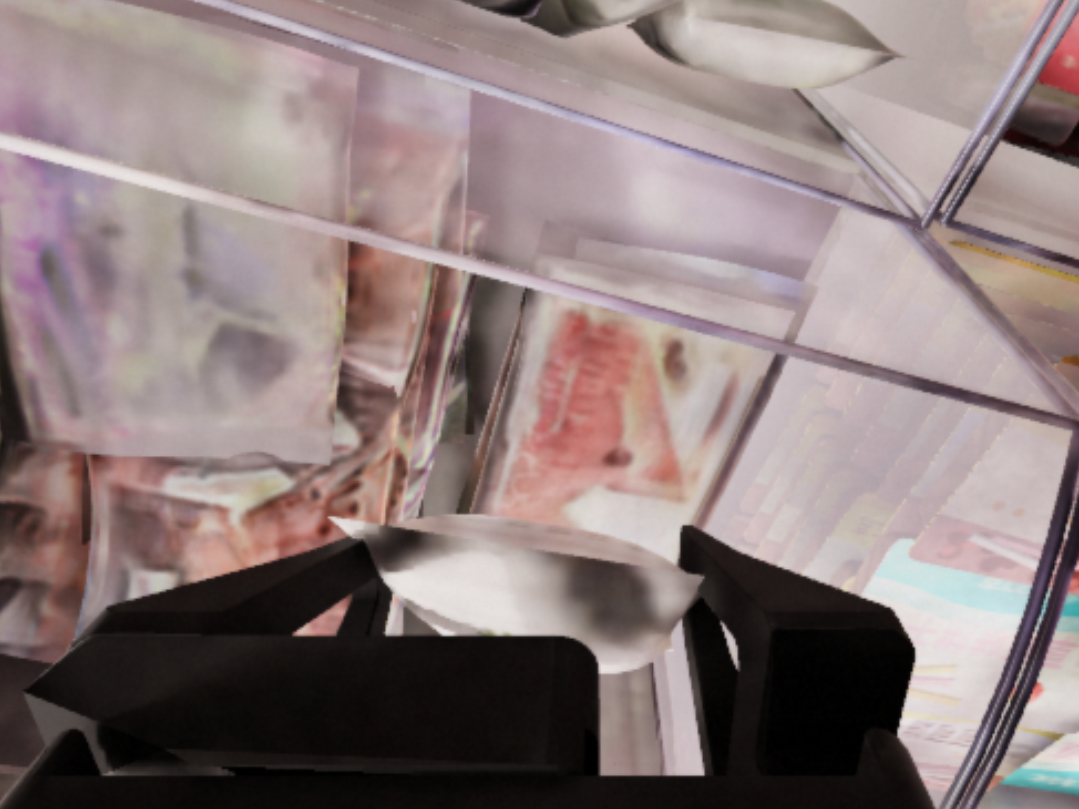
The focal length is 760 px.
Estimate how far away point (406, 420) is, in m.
0.295
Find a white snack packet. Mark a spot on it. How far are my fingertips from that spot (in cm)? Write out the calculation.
Where the fingertips would meet: at (536, 549), depth ≈ 18.2 cm
White snack packet: at (492, 570), depth ≈ 15.7 cm
Ahead = object depth - fingertip depth = 15.7 - 18.2 = -2.5 cm
Right of the fingertips ≈ -0.7 cm
Down from the fingertips ≈ 0.2 cm
Total distance = √(ahead² + right² + down²) = √((-2.5)² + (-0.7)² + 0.2²) = 2.6 cm
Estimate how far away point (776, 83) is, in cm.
27.7
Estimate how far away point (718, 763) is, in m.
0.144
